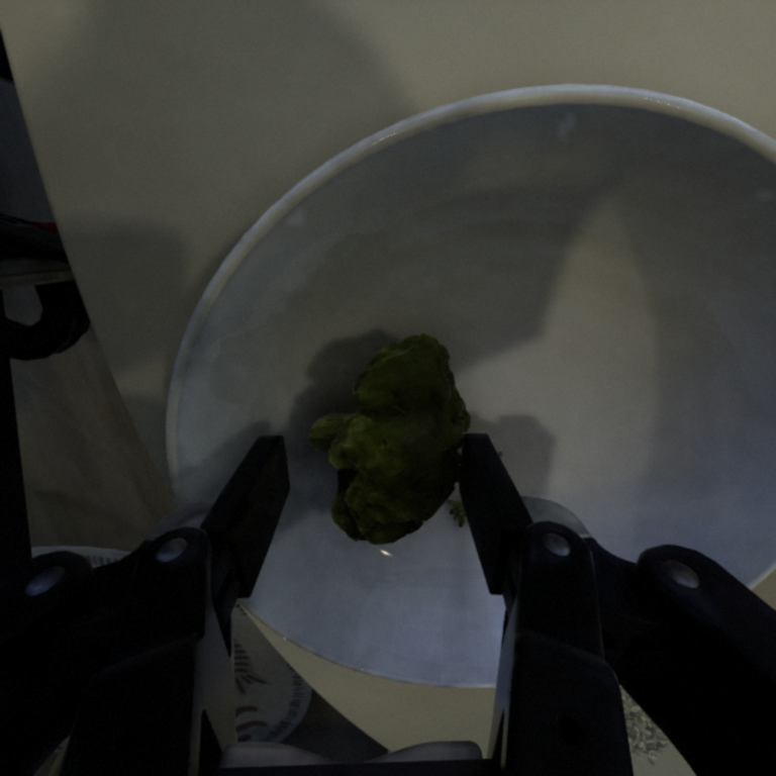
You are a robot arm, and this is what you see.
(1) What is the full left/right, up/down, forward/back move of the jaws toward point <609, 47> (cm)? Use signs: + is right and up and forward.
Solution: (+6.7, +11.3, +3.6)
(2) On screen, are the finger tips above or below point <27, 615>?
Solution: above
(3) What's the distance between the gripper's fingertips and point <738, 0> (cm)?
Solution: 16.2
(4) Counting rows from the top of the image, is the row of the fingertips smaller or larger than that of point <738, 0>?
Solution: larger
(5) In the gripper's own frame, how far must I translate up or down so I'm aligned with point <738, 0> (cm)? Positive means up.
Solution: +12.3
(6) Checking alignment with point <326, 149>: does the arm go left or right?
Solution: left
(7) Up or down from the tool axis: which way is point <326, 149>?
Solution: up
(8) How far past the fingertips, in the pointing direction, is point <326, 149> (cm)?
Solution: 3.6
